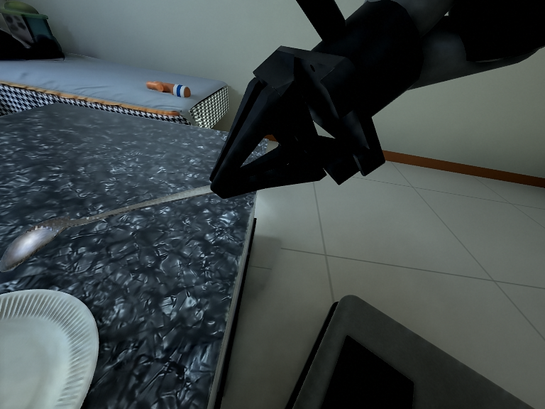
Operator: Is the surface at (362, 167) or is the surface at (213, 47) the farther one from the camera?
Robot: The surface at (213, 47)
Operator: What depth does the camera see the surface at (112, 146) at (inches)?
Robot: 20.0 inches
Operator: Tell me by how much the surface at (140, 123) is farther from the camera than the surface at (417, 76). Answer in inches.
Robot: 20.6 inches
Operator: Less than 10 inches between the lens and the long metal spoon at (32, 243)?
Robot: Yep
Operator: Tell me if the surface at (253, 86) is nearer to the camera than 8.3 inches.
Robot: Yep
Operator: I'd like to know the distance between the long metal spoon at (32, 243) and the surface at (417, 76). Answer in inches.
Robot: 10.3 inches
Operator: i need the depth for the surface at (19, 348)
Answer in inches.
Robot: 7.6 inches
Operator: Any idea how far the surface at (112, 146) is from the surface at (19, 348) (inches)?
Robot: 17.7 inches
